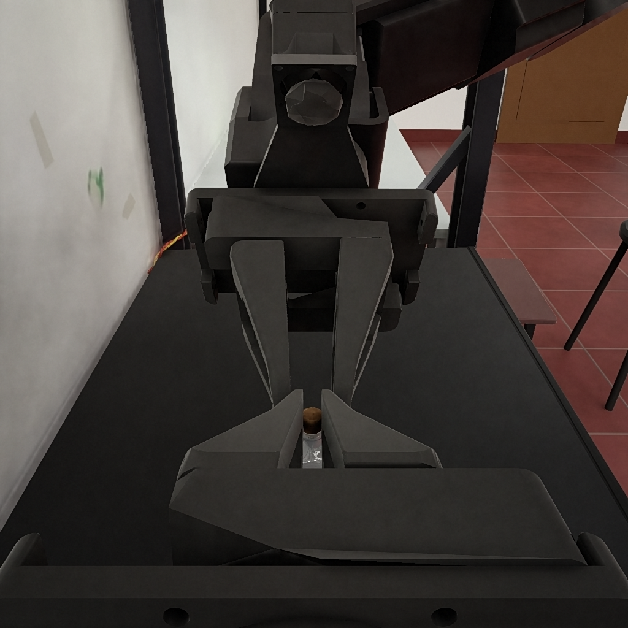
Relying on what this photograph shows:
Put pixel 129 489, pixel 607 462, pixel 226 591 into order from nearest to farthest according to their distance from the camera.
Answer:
pixel 226 591 → pixel 129 489 → pixel 607 462

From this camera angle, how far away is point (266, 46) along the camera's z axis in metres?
0.290

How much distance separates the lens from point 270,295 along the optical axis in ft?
0.654

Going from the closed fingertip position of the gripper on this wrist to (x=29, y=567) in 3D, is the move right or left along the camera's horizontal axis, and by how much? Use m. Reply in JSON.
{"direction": "left", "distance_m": 0.044}

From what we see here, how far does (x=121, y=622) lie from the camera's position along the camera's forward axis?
0.270ft

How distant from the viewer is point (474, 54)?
1.221 ft

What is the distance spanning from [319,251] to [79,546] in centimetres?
24.4

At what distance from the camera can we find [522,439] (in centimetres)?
40.7

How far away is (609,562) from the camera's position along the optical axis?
0.285 ft

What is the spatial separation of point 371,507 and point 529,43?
0.369 metres

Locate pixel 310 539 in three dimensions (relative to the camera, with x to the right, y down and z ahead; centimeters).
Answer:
(-0.1, 3.9, 9.4)

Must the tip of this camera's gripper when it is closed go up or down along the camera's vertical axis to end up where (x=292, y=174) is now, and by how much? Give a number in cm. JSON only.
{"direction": "up", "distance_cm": 8.6}

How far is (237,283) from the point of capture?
0.211 metres

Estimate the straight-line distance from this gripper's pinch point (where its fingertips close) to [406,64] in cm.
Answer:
24.4

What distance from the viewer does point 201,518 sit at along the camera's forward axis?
96mm

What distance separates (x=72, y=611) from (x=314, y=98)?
140mm

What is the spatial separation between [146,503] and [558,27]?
1.386 feet

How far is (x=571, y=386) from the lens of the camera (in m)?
1.623

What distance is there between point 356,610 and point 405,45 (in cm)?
32.1

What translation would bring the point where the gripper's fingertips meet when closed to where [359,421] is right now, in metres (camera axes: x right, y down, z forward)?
(0.012, -0.005, -0.051)

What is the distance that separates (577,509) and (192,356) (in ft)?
1.069

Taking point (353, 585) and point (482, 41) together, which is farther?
point (482, 41)

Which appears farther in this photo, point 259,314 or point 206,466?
point 259,314

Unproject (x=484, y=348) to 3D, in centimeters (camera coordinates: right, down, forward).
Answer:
(15.8, 3.2, 51.0)

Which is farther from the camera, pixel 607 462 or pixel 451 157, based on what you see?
pixel 607 462

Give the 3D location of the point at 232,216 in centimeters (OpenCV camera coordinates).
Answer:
(-3.2, -3.7, 21.2)

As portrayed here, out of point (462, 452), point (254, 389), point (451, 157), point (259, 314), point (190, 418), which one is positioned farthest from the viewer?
point (451, 157)
